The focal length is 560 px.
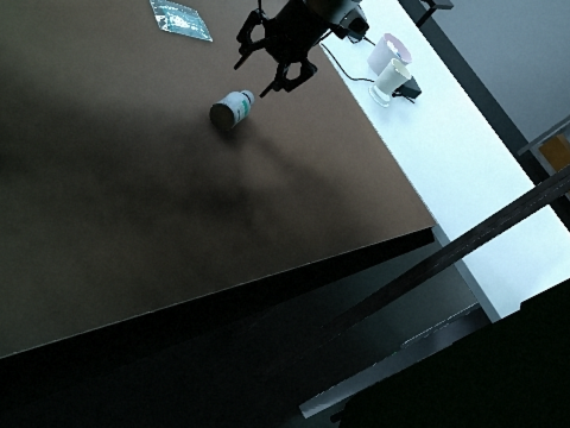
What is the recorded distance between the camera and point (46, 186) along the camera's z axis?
664mm

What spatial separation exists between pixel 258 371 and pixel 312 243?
0.83 meters

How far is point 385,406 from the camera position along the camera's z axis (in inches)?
36.92

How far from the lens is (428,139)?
148.9 centimetres

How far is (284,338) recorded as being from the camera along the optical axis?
177.9 centimetres

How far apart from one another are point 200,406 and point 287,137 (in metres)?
0.79

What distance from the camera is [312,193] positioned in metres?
1.01

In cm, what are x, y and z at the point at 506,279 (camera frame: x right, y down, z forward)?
(51.0, 15.2, 130.7)

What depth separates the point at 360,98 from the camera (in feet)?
4.50

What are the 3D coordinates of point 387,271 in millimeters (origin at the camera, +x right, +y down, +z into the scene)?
(428, 240, 2355)

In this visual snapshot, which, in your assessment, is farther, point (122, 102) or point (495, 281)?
point (495, 281)

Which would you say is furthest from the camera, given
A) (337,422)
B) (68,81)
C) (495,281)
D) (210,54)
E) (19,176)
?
(337,422)

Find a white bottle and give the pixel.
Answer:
[228, 107]

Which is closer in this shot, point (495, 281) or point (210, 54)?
point (210, 54)

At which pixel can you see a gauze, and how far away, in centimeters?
(177, 17), 103.7 centimeters

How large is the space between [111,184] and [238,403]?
98.7cm

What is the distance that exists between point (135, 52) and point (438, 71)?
123.8 centimetres

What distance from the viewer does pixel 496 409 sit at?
43.1 cm

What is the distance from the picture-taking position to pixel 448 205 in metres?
1.34
